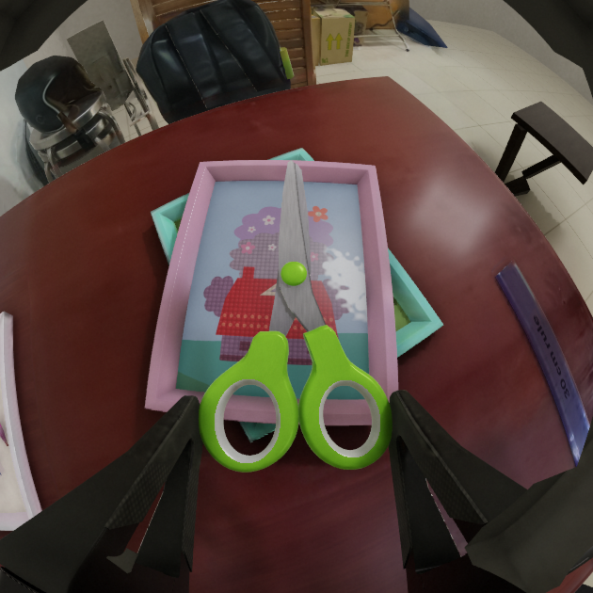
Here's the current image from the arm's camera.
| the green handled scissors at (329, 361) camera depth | 10 cm. |
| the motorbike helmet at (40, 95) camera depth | 50 cm. |
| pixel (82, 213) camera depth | 23 cm. |
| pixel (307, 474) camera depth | 16 cm. |
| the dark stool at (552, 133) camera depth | 83 cm. |
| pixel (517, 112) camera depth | 85 cm. |
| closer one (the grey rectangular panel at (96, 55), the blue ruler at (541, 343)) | The blue ruler. |
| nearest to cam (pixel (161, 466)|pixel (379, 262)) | Pixel (161, 466). |
